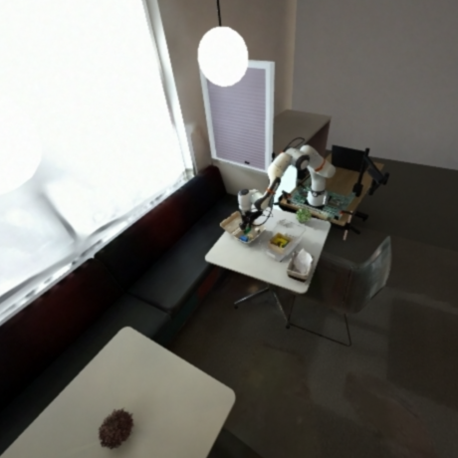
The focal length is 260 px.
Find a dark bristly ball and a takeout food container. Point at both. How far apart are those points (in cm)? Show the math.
Dark bristly ball: at (114, 431), depth ≈ 104.1 cm
Takeout food container: at (228, 222), depth ≈ 210.4 cm
Gap in the image plane ≈ 92.2 cm
Depth gap = 210.4 - 104.1 = 106.3 cm
Total distance = √(gap in the image plane² + depth gap²) = √(92.2² + 106.3²) = 140.7 cm
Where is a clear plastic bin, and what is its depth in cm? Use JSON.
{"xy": [289, 229], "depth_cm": 201.3}
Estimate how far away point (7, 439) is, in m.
1.34
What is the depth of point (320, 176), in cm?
212.3
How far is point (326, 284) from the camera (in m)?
2.03
